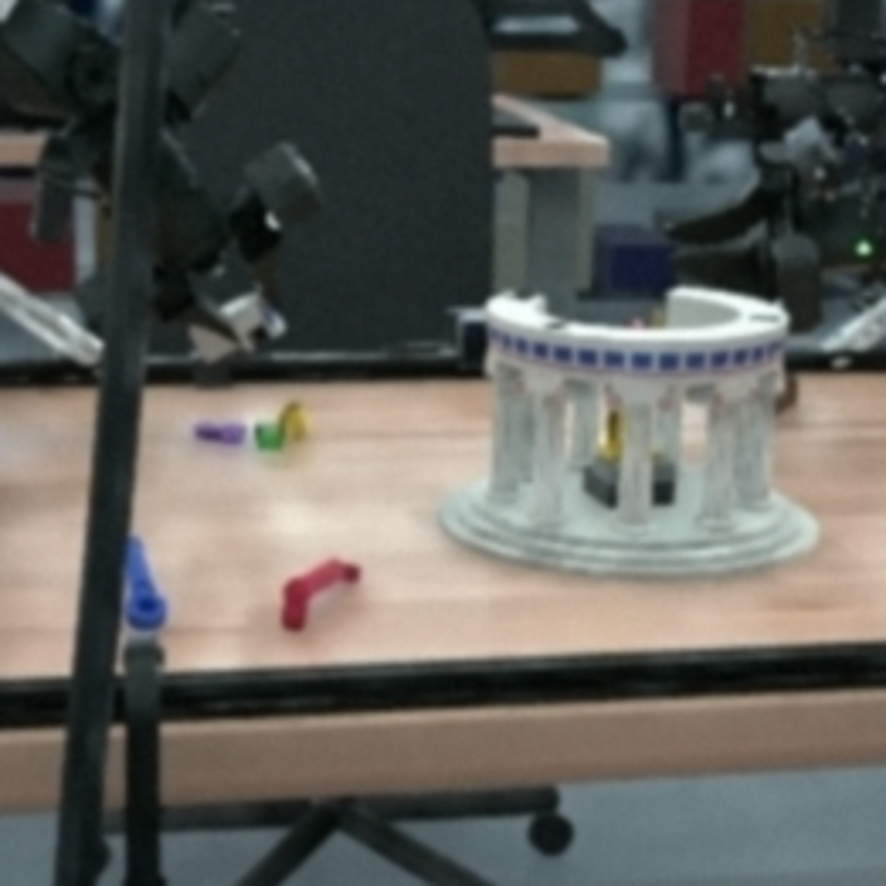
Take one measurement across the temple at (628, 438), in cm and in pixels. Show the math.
Actual size ≈ 14.4 cm
Edges: (628, 330), (628, 580)
Apparent size = 580 − 330 = 250 px
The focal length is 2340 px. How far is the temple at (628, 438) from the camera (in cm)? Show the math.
Depth = focal length × actual size / apparent size = 2340 × 14.4 / 250 = 134.8 cm
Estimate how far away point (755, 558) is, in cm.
138.2
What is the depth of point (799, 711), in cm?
116.8
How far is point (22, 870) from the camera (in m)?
2.922
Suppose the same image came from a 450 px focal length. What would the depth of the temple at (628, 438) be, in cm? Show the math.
Depth = focal length × actual size / apparent size = 450 × 14.4 / 250 = 25.9 cm
